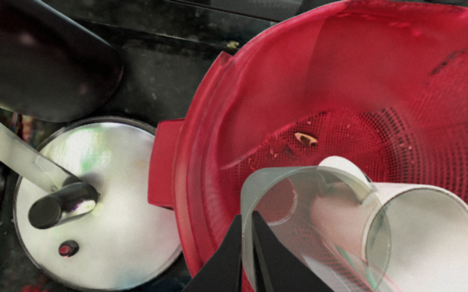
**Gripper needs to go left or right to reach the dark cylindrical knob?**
The dark cylindrical knob? left.

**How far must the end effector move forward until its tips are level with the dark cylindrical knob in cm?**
Approx. 3.0cm.

